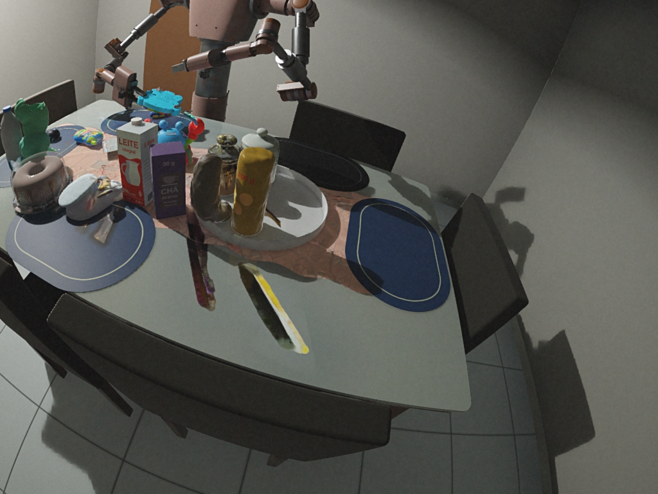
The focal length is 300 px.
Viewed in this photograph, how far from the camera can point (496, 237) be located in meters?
0.743

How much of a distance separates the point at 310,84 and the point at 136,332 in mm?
921

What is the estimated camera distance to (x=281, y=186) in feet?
2.816

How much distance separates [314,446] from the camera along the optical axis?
37.4cm

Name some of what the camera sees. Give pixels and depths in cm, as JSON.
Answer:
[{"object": "cake container", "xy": [30, 186], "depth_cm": 46.6}, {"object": "yellow packet", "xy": [256, 169], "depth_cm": 55.6}, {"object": "white round tray", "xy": [301, 213], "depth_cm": 79.2}, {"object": "placemat", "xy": [421, 278], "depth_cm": 74.3}]

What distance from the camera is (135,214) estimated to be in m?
0.621

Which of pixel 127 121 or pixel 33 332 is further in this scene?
pixel 127 121

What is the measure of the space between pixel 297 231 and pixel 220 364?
45.5 centimetres

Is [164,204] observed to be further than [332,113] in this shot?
No

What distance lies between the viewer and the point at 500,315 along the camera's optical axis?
2.013ft

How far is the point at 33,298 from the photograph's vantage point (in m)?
0.342

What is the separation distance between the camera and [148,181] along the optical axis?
628mm

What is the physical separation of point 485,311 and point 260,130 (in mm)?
736

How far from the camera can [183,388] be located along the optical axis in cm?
28.4

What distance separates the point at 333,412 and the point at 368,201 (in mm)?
722

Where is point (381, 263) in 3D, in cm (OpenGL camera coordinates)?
(13.0, -4.1, -74.1)

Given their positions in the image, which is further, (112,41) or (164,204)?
(112,41)

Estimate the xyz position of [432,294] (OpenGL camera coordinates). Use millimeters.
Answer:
(255, -118, -709)
